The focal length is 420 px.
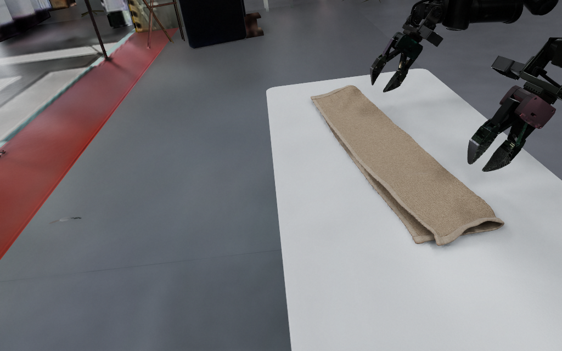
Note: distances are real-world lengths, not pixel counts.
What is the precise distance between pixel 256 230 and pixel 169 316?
60.8cm

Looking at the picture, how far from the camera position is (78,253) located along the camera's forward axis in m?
2.16

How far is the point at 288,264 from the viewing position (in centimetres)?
76.6

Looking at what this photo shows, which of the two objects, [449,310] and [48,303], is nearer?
[449,310]

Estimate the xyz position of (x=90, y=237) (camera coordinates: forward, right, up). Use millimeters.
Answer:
(2261, -1018, -334)

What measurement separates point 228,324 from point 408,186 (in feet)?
3.46

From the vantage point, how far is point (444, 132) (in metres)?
1.13

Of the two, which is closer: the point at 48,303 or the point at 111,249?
the point at 48,303

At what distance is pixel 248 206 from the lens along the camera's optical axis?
2.33 m

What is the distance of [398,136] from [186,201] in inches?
63.48

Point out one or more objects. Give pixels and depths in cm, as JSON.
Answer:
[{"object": "long tan towel", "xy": [446, 219], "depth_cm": 81.0}]

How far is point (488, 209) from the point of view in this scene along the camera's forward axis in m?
0.82

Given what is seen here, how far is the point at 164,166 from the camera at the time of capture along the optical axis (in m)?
2.85

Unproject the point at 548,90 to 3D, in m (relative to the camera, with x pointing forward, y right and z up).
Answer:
(0.764, 0.484, 0.153)

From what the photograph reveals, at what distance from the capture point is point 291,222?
86.9 centimetres

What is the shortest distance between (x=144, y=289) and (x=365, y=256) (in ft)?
4.58

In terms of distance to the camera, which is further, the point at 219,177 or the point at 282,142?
the point at 219,177

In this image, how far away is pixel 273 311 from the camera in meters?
1.68
